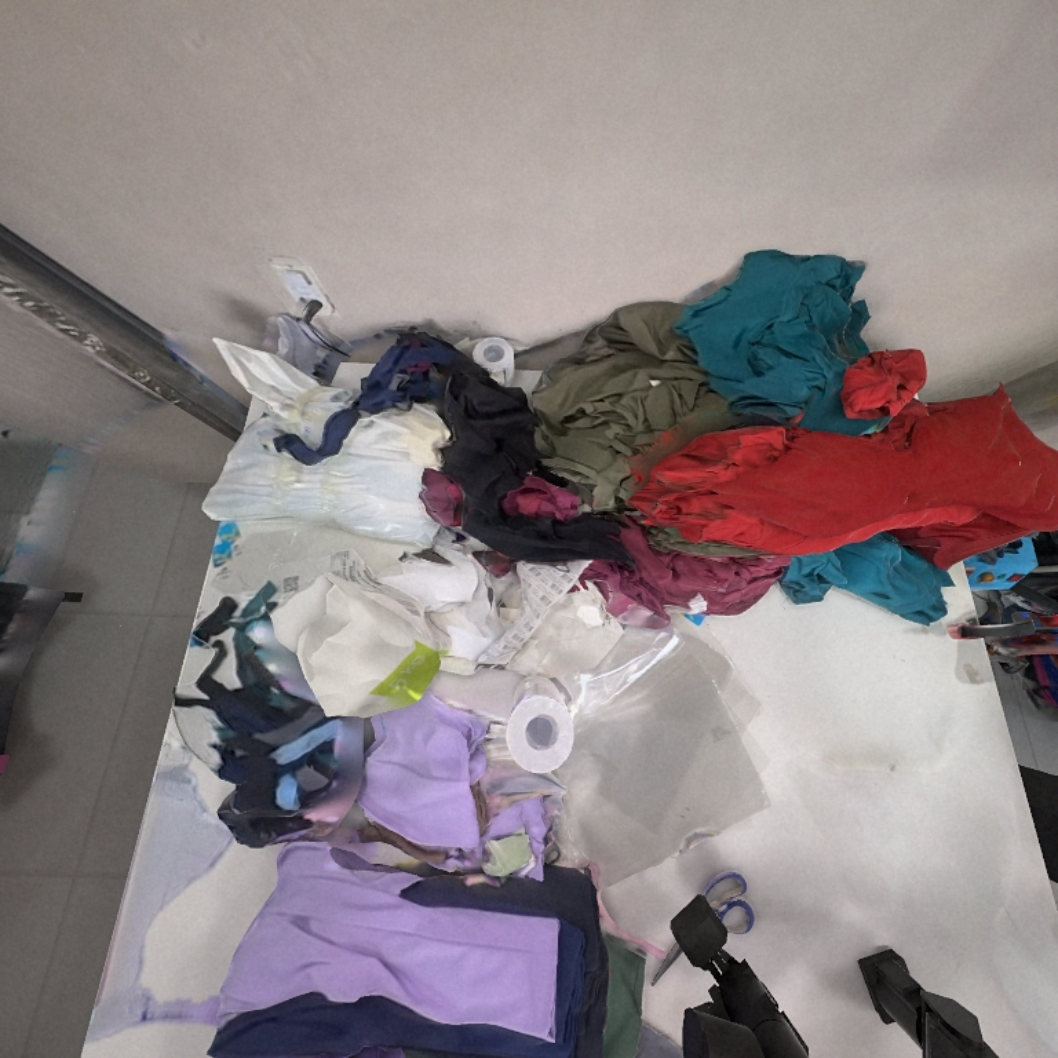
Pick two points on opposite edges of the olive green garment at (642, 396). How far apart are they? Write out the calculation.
Real size ≈ 34.5 cm
Edges: (548, 470), (709, 345)
Apparent size = sqrt((709 - 548)^2 + (470 - 345)^2) = 204 px
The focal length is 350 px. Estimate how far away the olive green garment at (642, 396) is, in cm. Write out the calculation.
Depth = focal length * real size / apparent size = 350 * 34.5 / 204 = 59.2 cm
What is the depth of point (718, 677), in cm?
63.4
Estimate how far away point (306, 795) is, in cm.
51.7
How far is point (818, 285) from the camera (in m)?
0.551
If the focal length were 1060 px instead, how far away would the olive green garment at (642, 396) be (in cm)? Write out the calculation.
Depth = focal length * real size / apparent size = 1060 * 34.5 / 204 = 179.3 cm
